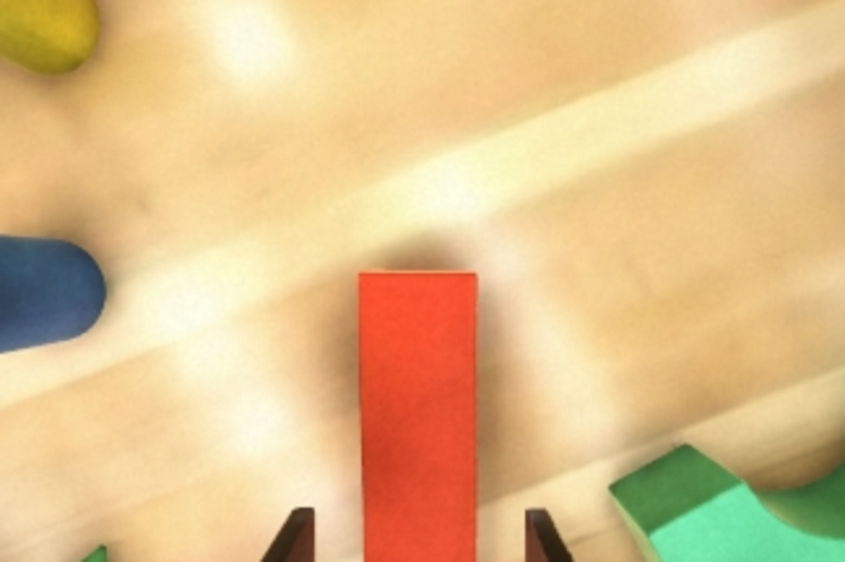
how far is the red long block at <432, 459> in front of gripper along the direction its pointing Approximately 0.8 centimeters.
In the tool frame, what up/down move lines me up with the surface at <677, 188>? Up by 11.0 centimeters.
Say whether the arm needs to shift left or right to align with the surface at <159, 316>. Left.
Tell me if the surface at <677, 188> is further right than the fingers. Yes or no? Yes.
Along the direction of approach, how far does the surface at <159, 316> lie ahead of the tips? Approximately 4.4 centimeters.
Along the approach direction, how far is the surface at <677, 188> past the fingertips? Approximately 4.5 centimeters.
